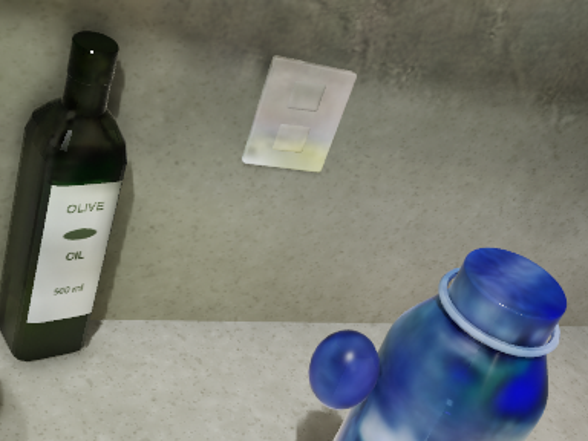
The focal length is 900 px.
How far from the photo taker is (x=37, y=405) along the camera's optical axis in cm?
66.5

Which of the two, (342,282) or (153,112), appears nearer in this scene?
(153,112)

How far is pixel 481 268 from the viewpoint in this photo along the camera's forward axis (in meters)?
0.487

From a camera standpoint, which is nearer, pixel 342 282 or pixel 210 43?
pixel 210 43

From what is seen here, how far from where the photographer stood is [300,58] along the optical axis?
26.07 inches

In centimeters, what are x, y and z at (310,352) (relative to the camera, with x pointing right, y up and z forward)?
(1.4, -11.9, 80.7)

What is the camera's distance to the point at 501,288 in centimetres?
47.7

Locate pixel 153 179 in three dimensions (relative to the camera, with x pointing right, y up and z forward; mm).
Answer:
(-108, 31, 688)

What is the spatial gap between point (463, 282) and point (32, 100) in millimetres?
323

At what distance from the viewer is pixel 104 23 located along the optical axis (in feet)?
1.963

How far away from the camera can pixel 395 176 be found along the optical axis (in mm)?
763

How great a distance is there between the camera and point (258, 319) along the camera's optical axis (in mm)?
818

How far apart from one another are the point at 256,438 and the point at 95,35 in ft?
1.085

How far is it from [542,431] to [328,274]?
0.794 ft

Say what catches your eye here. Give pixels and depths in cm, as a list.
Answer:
- olive oil bottle (65, 273): 65.1 cm

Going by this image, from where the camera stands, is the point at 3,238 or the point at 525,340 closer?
the point at 525,340

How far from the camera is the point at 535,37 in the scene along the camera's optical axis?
0.717 metres

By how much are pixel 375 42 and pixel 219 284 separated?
0.249 m
